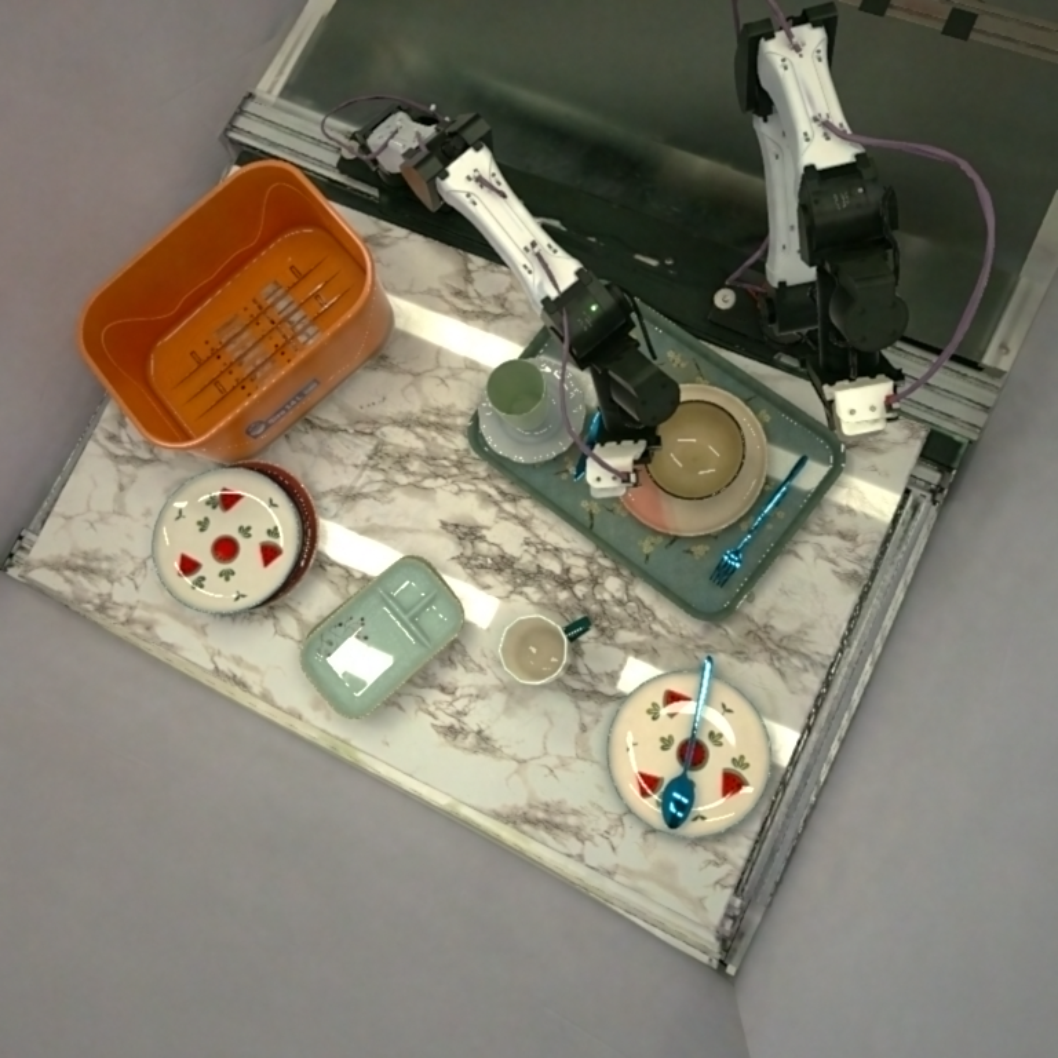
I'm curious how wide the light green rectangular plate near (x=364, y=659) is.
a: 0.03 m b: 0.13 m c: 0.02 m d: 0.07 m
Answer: b
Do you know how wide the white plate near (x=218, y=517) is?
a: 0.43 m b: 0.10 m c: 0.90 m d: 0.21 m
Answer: d
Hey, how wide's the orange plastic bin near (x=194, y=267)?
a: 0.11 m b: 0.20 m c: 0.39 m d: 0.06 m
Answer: c
